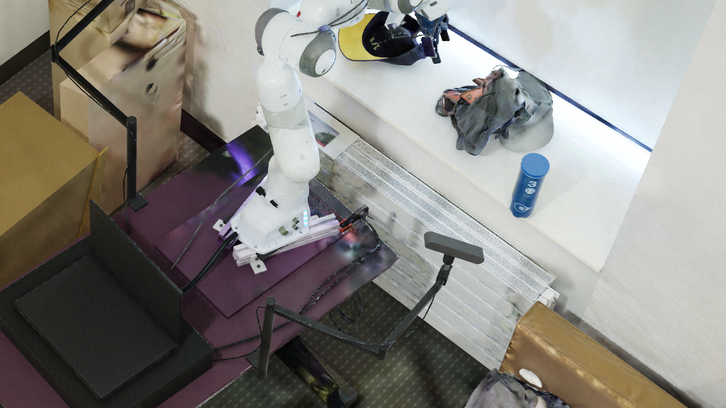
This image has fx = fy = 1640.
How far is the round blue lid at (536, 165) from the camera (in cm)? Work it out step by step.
Physical span ≈ 8.0 cm
Endpoints: (520, 165), (549, 165)
Span in the image = 549 − 520 = 29 px
Depth = focal length × physical span / span in the image = 1640 × 8.0 / 29 = 452.4 cm
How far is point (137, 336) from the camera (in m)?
4.13
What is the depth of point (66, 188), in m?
4.58
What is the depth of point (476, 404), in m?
4.50
